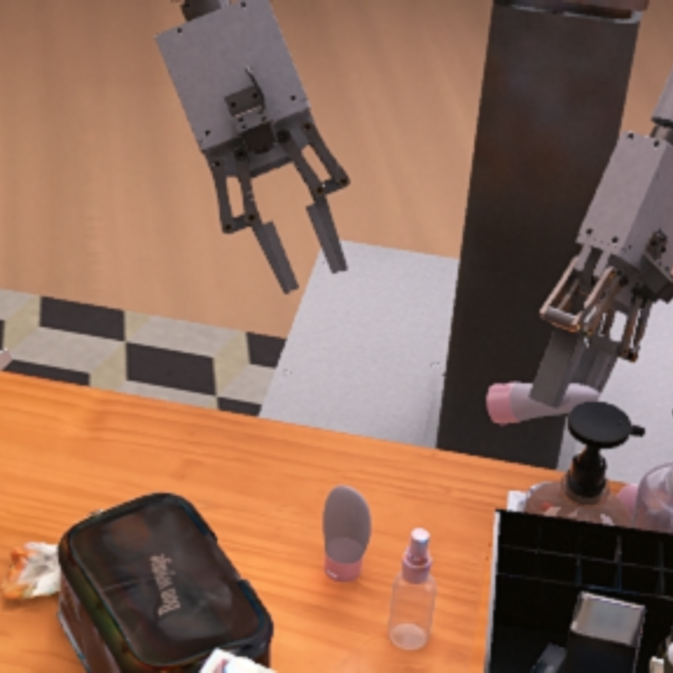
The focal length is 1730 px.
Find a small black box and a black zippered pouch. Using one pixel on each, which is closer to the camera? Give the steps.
Small black box: pixel (601, 622), depth: about 108.4 cm
Black zippered pouch: pixel (132, 620), depth: about 122.1 cm
Depths: 108.4 < 122.1
Closer to the camera: small black box
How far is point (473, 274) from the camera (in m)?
1.830
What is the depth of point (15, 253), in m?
3.042
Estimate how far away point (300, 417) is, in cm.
205.1
